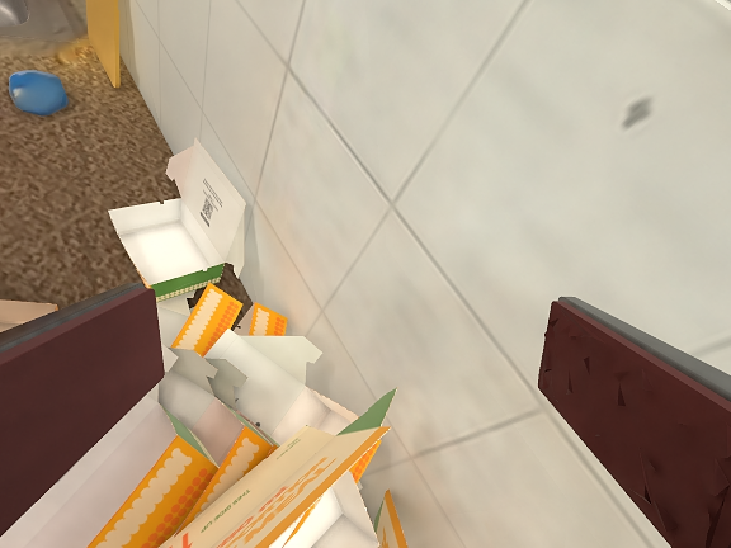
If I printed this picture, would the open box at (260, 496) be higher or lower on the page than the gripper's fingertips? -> In the picture, the open box at (260, 496) appears lower than the gripper's fingertips.
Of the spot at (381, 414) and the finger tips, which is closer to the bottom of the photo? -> The spot at (381, 414) is nearer the bottom of the photo than the finger tips.
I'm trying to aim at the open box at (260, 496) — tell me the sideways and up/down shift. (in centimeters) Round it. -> I'd say 8 centimetres to the left and 20 centimetres down.
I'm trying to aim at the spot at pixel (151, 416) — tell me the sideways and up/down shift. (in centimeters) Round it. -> I'd say 22 centimetres to the left and 20 centimetres down.
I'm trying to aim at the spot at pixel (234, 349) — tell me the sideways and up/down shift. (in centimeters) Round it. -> I'd say 16 centimetres to the left and 16 centimetres down.
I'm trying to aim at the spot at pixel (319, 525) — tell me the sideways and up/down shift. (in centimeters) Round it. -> I'd say 4 centimetres to the left and 29 centimetres down.
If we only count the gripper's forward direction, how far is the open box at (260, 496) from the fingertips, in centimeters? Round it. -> 15 centimetres along the approach axis.
